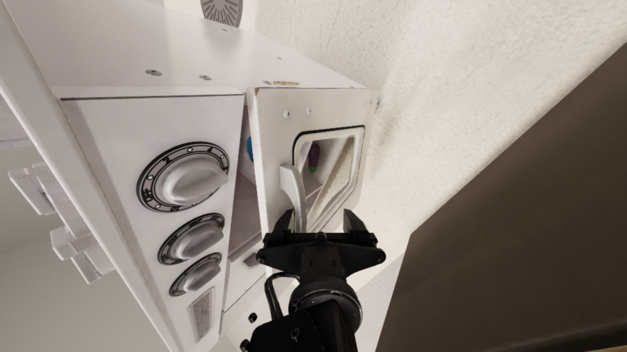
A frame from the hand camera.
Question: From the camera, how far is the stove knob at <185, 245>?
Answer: Approximately 0.160m.

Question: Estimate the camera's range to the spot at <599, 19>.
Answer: Approximately 0.258m.

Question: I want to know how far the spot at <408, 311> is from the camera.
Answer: Approximately 0.282m.

